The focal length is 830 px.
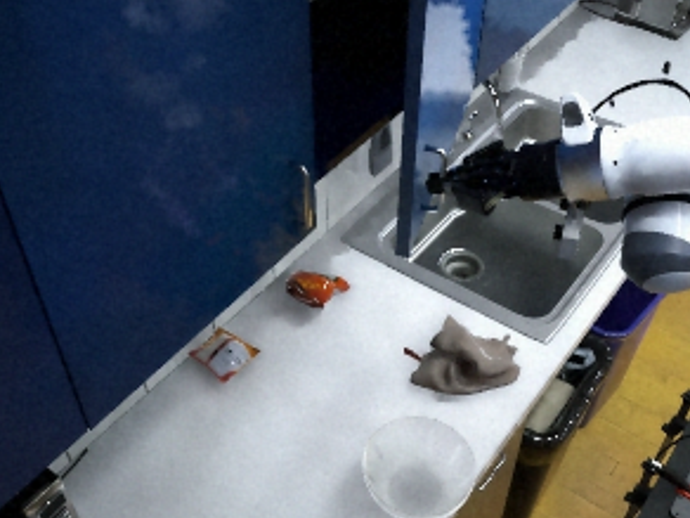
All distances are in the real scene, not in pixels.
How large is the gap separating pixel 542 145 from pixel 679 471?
0.88m

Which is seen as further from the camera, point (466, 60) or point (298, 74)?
point (466, 60)

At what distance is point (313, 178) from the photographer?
1133 mm

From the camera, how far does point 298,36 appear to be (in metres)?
0.97

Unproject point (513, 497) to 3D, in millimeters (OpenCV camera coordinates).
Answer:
(454, 644, 2288)

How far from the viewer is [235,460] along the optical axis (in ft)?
5.18

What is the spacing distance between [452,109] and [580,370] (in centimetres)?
118.5

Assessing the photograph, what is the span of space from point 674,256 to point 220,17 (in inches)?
22.68

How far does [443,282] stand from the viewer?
6.253ft

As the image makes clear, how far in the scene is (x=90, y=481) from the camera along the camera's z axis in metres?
1.54

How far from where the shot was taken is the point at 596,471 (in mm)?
2553

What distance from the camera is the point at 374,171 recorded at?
1863 mm

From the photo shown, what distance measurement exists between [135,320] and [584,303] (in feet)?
3.95

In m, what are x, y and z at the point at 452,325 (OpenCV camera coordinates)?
(0.220, 0.136, 1.734)

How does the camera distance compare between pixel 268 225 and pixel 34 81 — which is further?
pixel 268 225

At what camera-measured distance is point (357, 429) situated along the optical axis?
5.351ft

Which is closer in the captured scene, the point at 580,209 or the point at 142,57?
the point at 142,57
